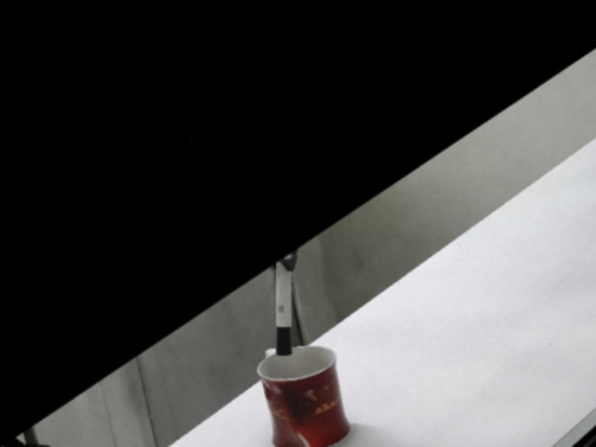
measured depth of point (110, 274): 192 cm
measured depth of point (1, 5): 181 cm
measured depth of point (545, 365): 297 cm
